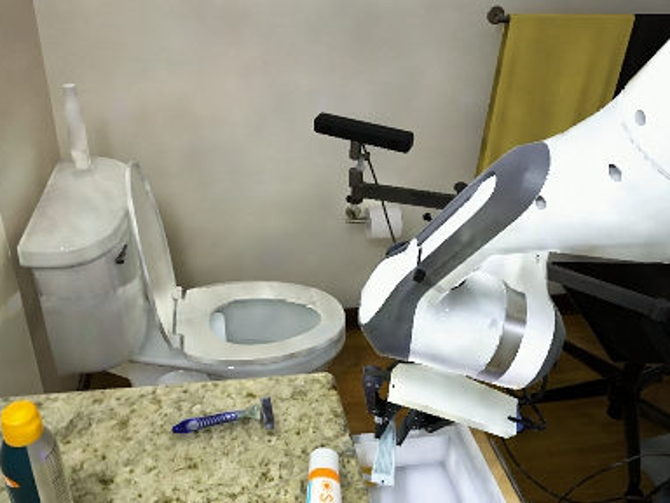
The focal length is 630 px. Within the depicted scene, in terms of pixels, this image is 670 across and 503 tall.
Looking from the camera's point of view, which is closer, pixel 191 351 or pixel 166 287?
pixel 191 351

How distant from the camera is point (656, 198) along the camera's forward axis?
370 millimetres

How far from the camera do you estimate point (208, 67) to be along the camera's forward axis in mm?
1731

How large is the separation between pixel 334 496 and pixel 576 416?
5.096 ft

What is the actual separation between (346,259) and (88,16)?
1082 mm

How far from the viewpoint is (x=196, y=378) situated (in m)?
1.61

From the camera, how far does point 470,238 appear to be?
1.488 ft

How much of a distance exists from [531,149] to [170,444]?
555mm

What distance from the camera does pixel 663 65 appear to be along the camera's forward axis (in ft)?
1.17

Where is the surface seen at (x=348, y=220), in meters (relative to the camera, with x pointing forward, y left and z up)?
(1.993, -0.040, 0.096)

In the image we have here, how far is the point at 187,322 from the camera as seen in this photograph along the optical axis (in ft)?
5.24

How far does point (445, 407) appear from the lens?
0.65 metres

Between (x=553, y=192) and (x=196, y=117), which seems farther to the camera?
(x=196, y=117)

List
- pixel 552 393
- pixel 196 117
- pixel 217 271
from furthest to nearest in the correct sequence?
pixel 217 271 → pixel 552 393 → pixel 196 117

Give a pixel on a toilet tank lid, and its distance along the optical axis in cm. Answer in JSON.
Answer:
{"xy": [70, 198], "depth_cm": 137.4}

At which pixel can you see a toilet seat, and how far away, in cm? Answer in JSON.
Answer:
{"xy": [328, 310], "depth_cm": 170.3}

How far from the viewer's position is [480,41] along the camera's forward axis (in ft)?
6.08

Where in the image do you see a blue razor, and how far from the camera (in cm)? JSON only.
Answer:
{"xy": [253, 413], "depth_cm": 78.7}

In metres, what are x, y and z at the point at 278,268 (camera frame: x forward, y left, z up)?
(2.118, 0.192, -0.056)

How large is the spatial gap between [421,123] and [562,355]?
3.213 ft
